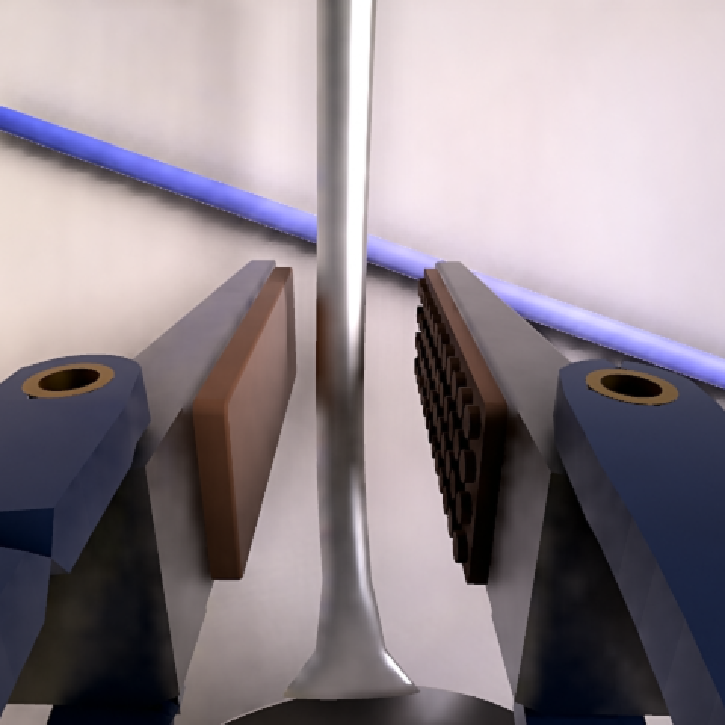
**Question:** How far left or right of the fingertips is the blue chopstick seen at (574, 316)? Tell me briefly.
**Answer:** 4.8 cm to the right.

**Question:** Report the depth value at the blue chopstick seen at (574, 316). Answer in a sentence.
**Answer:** Its depth is about 12.7 cm.

